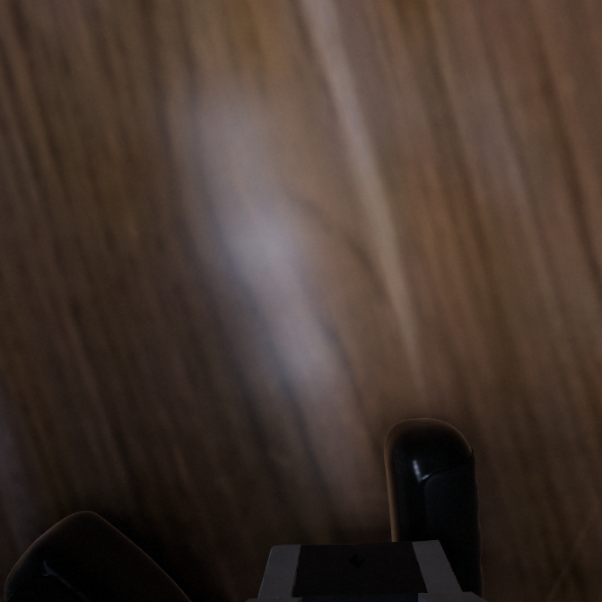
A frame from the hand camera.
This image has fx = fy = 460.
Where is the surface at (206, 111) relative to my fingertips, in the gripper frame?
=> 0.035 m to the left, then 0.097 m up, then 0.032 m forward
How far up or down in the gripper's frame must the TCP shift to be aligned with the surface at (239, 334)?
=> 0.042 m up
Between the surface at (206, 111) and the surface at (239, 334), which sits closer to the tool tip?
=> the surface at (239, 334)
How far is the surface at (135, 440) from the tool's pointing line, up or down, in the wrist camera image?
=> 0.016 m up
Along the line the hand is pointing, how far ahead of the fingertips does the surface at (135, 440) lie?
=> 0.032 m
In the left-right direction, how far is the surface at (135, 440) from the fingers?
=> 0.053 m to the left
